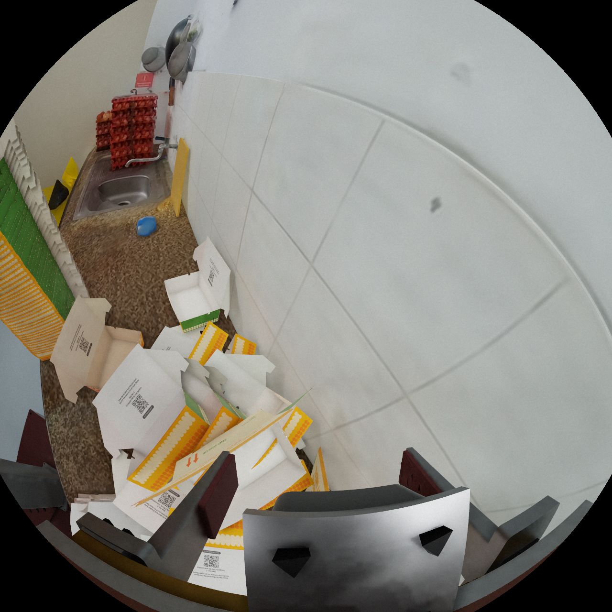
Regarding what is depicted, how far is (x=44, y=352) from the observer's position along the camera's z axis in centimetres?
34.4

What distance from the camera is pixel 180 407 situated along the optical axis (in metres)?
0.373

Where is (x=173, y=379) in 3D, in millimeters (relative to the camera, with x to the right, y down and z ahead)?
(-242, 134, 381)

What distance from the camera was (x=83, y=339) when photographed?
1.241ft

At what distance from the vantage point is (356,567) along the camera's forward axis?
0.015 meters

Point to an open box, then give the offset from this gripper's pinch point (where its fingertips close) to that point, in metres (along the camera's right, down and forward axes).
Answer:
(84,357), offset (-0.510, 0.033, 0.275)

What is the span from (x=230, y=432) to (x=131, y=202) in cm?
138.3

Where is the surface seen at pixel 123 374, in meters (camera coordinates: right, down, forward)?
(-0.346, 0.130, 0.350)

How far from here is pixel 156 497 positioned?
289 mm

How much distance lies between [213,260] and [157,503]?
0.583 metres

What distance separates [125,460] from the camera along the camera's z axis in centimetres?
30.6

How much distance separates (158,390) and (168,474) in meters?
0.160

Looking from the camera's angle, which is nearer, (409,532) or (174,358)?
(409,532)

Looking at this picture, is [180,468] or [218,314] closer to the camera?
[180,468]

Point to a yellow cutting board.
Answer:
(180, 160)

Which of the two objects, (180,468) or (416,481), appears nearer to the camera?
(416,481)

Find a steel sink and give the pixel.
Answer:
(105,180)

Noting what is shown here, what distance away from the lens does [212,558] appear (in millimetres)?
238

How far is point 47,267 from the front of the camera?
0.930ft

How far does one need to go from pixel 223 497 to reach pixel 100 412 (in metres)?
0.446
